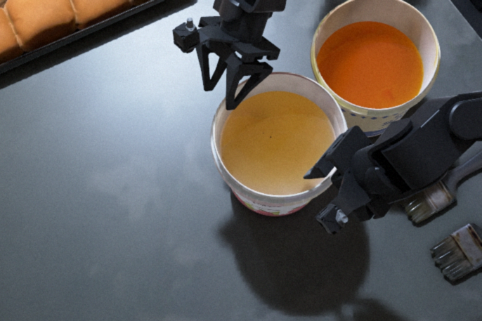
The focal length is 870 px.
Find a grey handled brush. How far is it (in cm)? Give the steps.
Pixel: (459, 244)
Endpoints: (451, 234), (473, 270)
Apparent size = √((473 - 451)² + (270 - 234)²) = 42 px
Physical size ≈ 6.1 cm
Distance = focal length · physical size / apparent size = 870 · 6.1 / 42 = 126.4 cm
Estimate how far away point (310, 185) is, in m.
1.193
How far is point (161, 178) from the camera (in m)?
1.337
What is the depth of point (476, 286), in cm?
127.5
